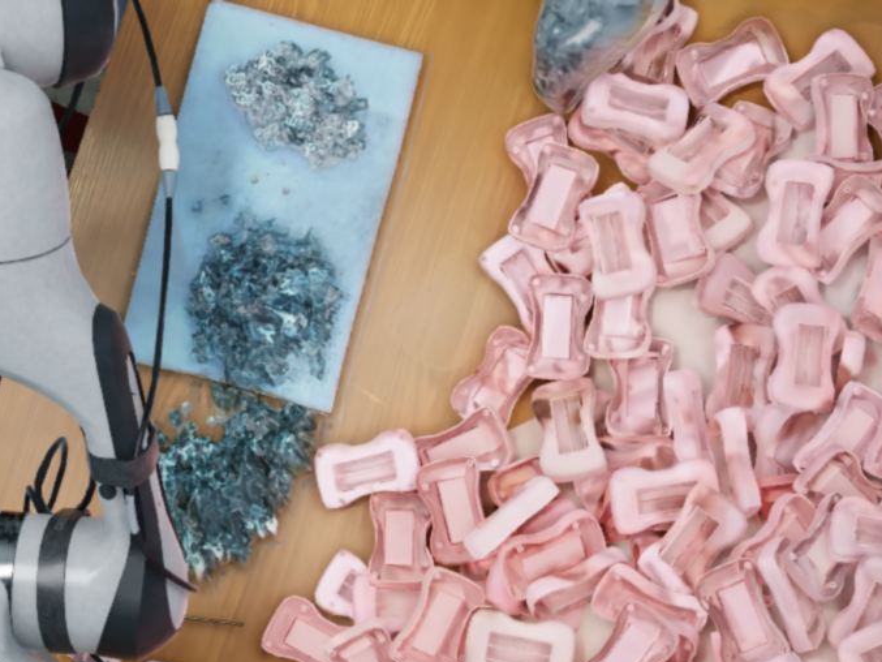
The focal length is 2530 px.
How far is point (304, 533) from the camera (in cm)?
208.7
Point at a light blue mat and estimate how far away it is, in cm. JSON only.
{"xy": [235, 38], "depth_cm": 211.7}
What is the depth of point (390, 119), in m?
2.099
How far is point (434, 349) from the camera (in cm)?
208.9
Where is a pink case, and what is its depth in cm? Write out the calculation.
Position in the image: (564, 359)
Edge pixels: (556, 379), (561, 273)
Size in pixels = sqrt((561 - 556)^2 + (379 - 273)^2) = 106 px
Real size ≈ 8.5 cm
Depth = focal length * real size / size in pixels = 2530 * 8.5 / 106 = 202.9 cm
